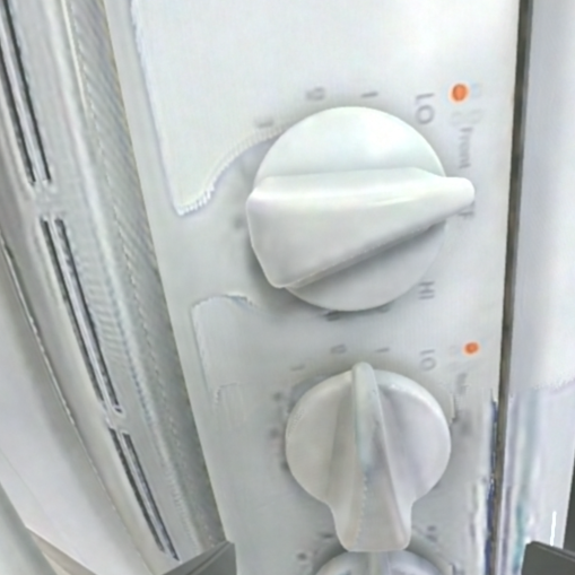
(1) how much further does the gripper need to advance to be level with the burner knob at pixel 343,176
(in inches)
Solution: 0.5 inches
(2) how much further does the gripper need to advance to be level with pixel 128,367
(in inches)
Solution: 1.7 inches
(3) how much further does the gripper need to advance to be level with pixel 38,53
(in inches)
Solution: 1.7 inches
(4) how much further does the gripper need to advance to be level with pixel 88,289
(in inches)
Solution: 1.8 inches
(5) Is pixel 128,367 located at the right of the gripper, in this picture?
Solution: no
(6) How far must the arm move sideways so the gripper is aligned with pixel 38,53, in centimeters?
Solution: left 9.9 centimeters
